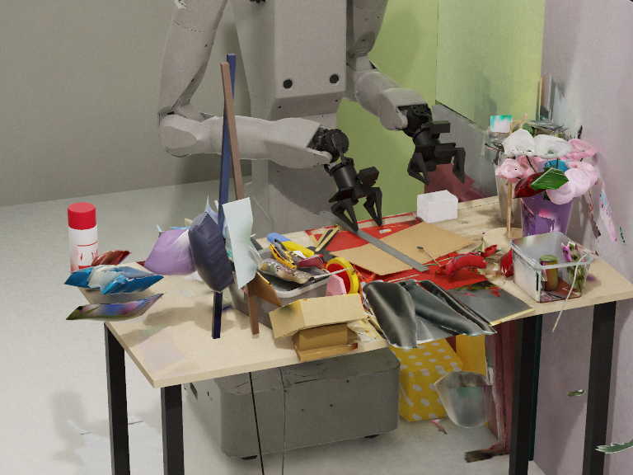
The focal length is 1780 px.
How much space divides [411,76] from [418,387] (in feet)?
3.058

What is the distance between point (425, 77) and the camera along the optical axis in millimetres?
5081

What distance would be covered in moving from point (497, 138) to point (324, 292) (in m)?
0.758

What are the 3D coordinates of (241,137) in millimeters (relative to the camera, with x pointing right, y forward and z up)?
(-182, 4333, 244)

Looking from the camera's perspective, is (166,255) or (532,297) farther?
(532,297)

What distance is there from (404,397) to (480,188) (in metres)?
0.621

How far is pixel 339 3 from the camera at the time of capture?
430.4 cm

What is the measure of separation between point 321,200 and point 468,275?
2.125 ft

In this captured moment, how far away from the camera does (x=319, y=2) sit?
4286mm

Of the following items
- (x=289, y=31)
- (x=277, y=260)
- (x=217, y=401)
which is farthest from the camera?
(x=217, y=401)

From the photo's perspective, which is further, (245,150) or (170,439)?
(245,150)

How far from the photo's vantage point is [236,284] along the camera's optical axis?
382.0 centimetres

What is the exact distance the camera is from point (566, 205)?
4.022m

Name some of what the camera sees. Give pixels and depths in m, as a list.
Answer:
- dark grey sheet (483,301): 3.914 m
- folded black wrap (382,296): 3.877 m
- white block (439,204): 4.307 m
- steel ruler (394,251): 4.147 m
- brown cardboard box (314,326): 3.648 m

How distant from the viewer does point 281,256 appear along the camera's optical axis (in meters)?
3.903

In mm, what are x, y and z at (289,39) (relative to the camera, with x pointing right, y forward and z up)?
(-65, 4297, 479)

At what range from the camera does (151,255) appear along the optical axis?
11.797 ft

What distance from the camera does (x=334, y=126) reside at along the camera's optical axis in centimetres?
449.5
